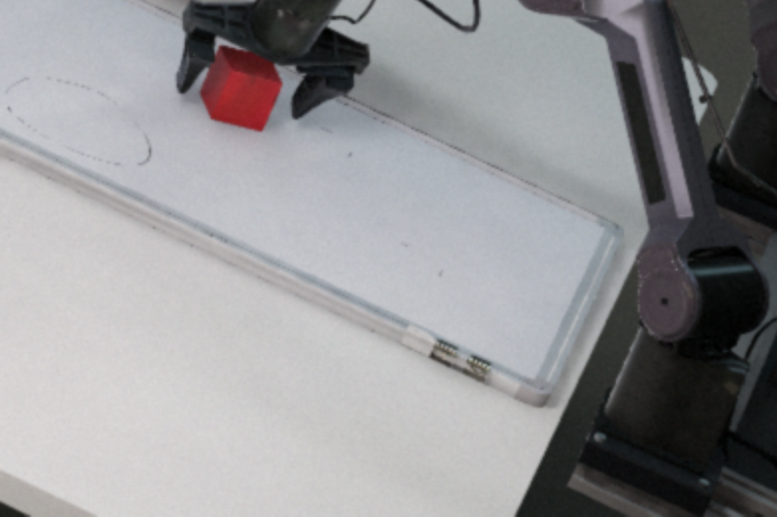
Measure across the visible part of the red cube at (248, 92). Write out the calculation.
Real size ≈ 6.5 cm
Edges: (207, 75), (274, 103)
Apparent size = sqrt((274 - 207)^2 + (103 - 75)^2) = 73 px
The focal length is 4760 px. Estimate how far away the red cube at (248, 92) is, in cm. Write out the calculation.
Depth = focal length * real size / apparent size = 4760 * 6.5 / 73 = 423.8 cm
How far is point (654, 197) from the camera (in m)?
3.706
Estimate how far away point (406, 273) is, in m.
3.971
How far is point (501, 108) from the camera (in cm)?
442.0
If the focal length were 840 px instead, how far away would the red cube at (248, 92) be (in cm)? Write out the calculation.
Depth = focal length * real size / apparent size = 840 * 6.5 / 73 = 74.8 cm
